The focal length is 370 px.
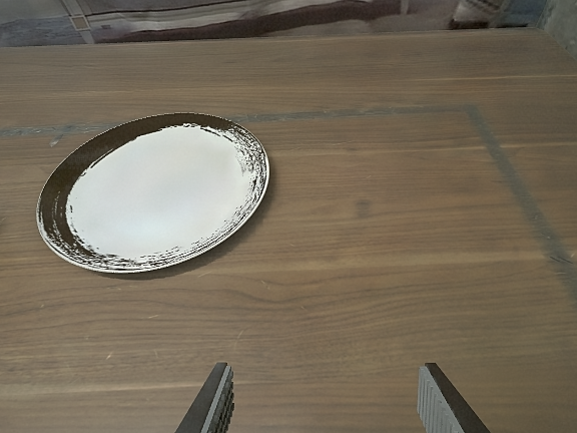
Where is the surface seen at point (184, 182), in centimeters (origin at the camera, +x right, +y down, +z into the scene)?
(-12.5, -4.1, 45.8)

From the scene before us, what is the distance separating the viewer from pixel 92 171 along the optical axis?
1.562ft

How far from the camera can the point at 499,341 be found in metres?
0.313

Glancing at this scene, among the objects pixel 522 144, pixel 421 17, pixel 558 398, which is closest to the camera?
pixel 558 398

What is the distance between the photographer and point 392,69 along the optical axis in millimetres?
618

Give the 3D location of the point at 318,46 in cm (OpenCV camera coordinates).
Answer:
(5.6, -31.4, 68.3)

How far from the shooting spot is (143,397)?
303mm

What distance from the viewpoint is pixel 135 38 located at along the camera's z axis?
726 mm

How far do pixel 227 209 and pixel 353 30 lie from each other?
501mm

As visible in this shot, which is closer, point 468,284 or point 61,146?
point 468,284

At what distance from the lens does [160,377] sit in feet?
1.025

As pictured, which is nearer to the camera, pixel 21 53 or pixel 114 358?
pixel 114 358

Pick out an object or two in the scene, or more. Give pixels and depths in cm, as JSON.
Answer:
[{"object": "white plate", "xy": [120, 185], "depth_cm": 46.0}]

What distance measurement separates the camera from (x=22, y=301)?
1.207ft

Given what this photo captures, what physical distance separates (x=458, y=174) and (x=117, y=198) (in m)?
0.410

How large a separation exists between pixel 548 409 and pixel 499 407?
0.122 ft

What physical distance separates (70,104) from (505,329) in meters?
0.653

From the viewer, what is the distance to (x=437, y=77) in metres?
0.596
